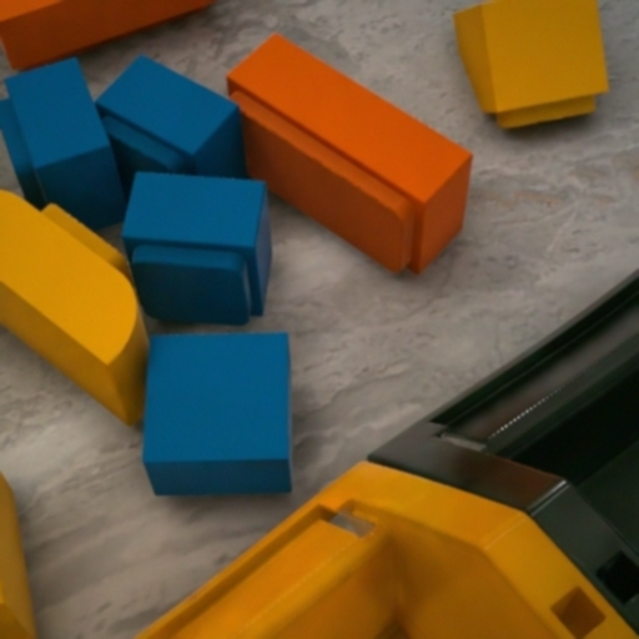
- Give the 3D distance separating the blue toy brick at (201, 422) and the orange toy brick at (397, 156). Answer in a sentence.
- The straight-line distance between the blue toy brick at (201, 422) and the orange toy brick at (397, 156) is 8.1 cm.
- Which object has the greater depth, the spot at pixel (522, 125) or the spot at pixel (615, 613)? Answer in a sentence.
- When the spot at pixel (522, 125) and the spot at pixel (615, 613) are compared by camera distance, the farther is the spot at pixel (522, 125).
- camera to the spot at pixel (458, 380) distance pls
Answer in a sentence.
- The spot at pixel (458, 380) lies at roughly 29.2 cm from the camera.
- Compared with the blue toy brick at (201, 422), is the yellow toy brick at (528, 39) farther from the camera? (Y/N)
- Y
- From the camera, how far is the orange toy brick at (397, 156)? Answer in a sentence.
- The z-distance from the camera to the orange toy brick at (397, 156) is 28.7 cm.
